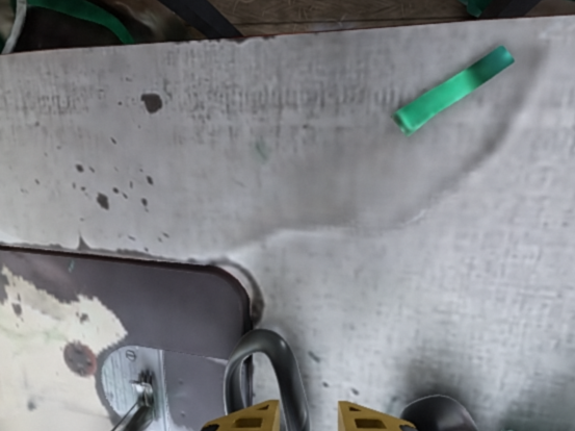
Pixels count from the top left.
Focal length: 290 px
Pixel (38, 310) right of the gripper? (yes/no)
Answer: No
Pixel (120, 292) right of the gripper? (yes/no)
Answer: No
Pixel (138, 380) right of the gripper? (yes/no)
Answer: No
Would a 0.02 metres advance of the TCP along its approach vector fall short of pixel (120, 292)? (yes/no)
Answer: Yes
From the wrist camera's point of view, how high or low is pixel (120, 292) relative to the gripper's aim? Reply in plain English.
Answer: The vertical component of pixel (120, 292)'s offset from the gripper axis, in the wrist image, is 0.04 metres up.
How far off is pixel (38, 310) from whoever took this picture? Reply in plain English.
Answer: From the viewpoint of this photo, pixel (38, 310) is 0.18 metres away.
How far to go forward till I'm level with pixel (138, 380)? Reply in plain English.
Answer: Measured along the approach axis, the fingertips are short of pixel (138, 380) by 0.04 metres.
